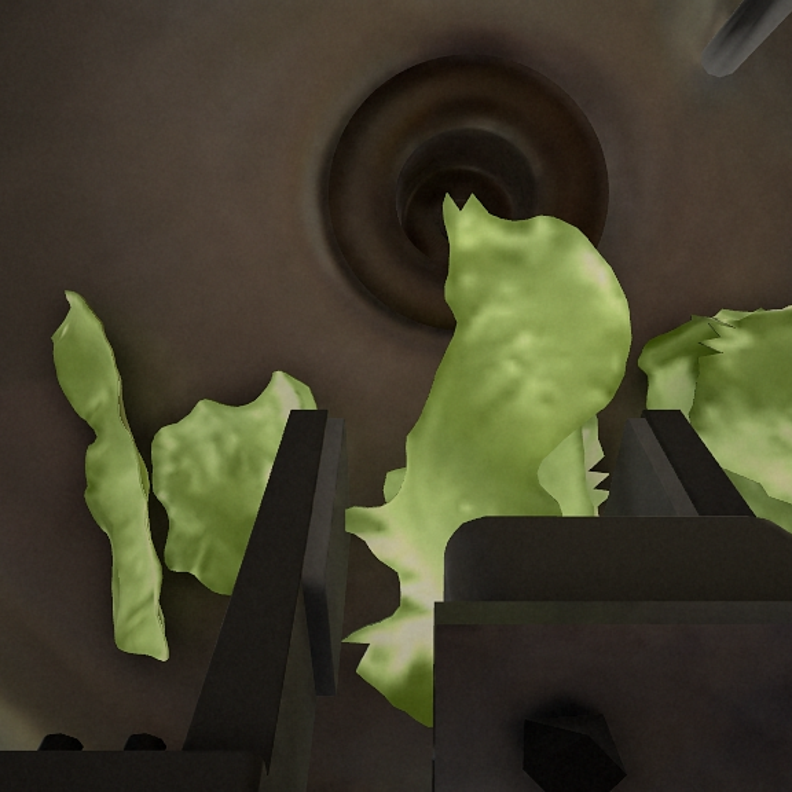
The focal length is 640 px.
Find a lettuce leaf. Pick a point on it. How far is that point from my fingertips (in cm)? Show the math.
Where the fingertips would meet: pixel (480, 474), depth: about 11.9 cm
Lettuce leaf: pixel (503, 389), depth: about 11.0 cm
Forward = object depth - fingertip depth = 11.0 - 11.9 = -0.9 cm
Right of the fingertips: about 0.3 cm
Down from the fingertips: about -1.6 cm
Total distance = sqrt(forward^2 + right^2 + down^2) = sqrt((-0.9)^2 + 0.3^2 + (-1.6)^2) = 1.9 cm
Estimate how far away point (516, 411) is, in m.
0.11
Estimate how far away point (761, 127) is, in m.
0.17
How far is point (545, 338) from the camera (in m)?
0.11
